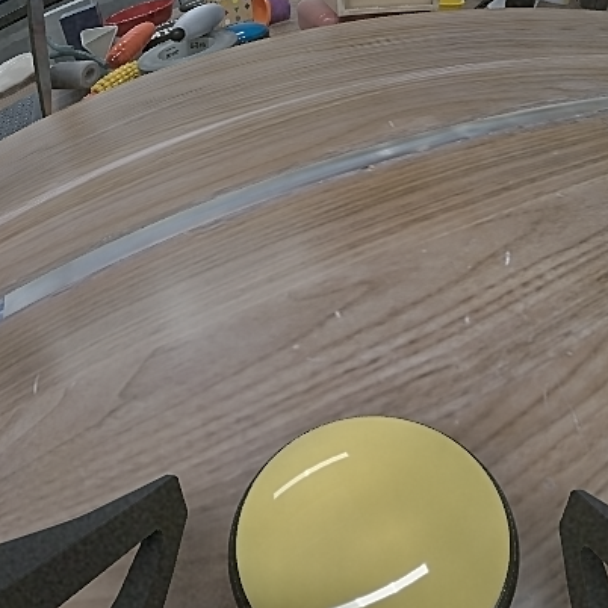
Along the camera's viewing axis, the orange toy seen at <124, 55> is 609 mm out.
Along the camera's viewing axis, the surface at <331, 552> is 95 mm out.
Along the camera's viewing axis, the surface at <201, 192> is 253 mm out.
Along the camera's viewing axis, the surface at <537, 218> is 209 mm out.
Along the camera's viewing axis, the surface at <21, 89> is 747 mm out.
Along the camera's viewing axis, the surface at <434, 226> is 212 mm out.
